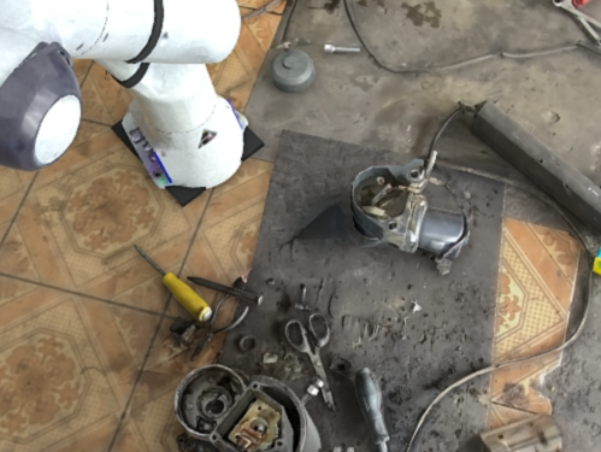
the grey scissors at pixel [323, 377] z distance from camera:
1.10 metres
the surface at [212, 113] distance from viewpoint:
1.16 metres
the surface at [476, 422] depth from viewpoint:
1.05 metres
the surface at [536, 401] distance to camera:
1.07 metres
